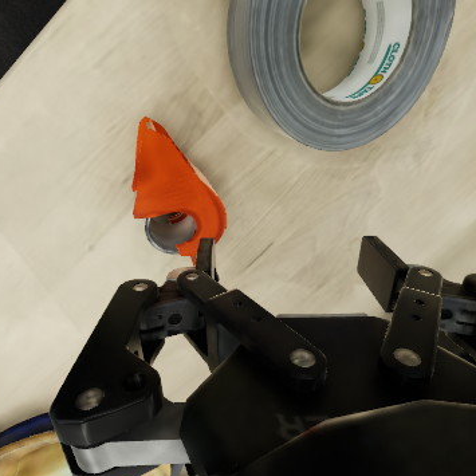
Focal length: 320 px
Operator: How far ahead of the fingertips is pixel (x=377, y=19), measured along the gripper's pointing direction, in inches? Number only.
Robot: 4.5
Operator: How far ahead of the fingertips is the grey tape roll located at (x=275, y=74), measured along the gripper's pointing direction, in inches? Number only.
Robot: 2.4
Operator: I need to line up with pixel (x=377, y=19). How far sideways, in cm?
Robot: right 7.4
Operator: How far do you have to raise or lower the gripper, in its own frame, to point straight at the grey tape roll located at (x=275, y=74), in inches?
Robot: up 3.4
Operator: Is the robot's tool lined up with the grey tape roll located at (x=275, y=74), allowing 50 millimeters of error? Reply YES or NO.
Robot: NO.
